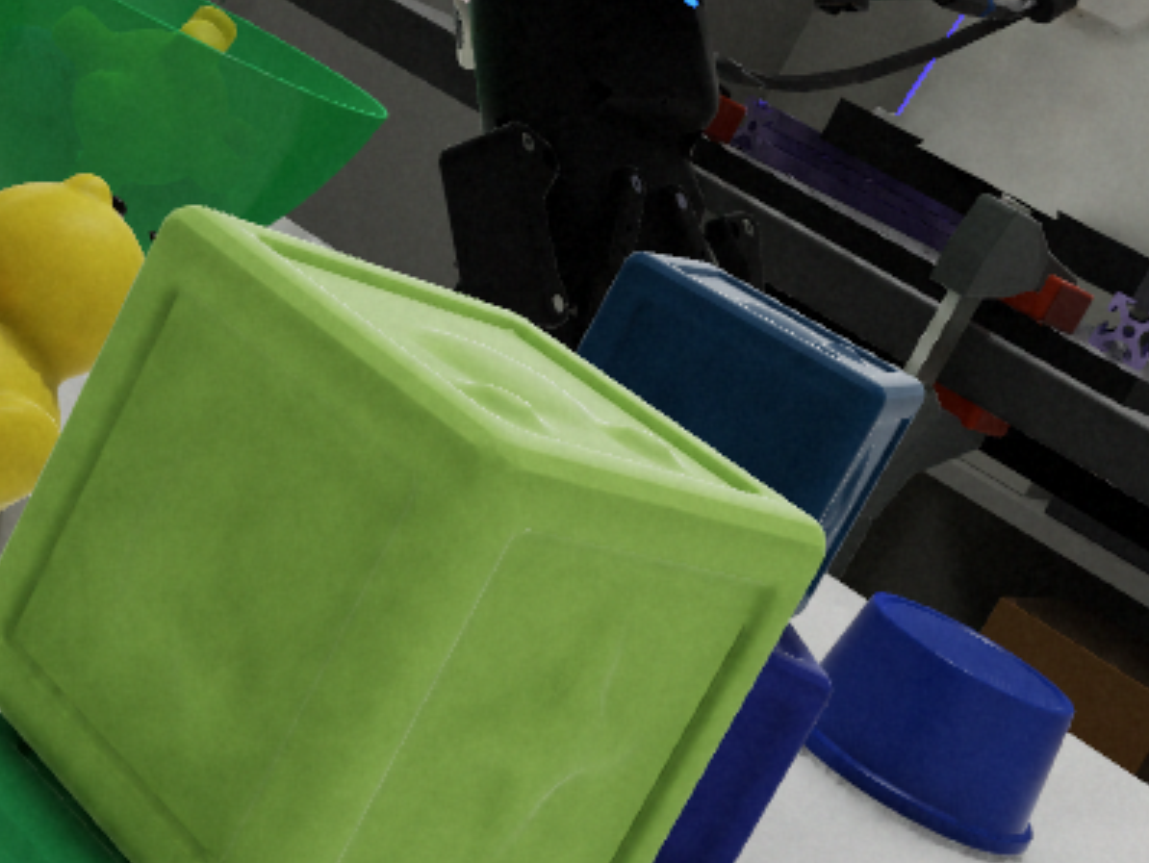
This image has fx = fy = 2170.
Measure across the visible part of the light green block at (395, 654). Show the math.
Real span ≈ 7.3 cm
Edges: (49, 458), (678, 814)
Span in the image = √((678 − 49)² + (814 − 458)²) = 723 px
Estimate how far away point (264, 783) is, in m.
0.191
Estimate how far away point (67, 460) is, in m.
0.216
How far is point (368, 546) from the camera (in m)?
0.190
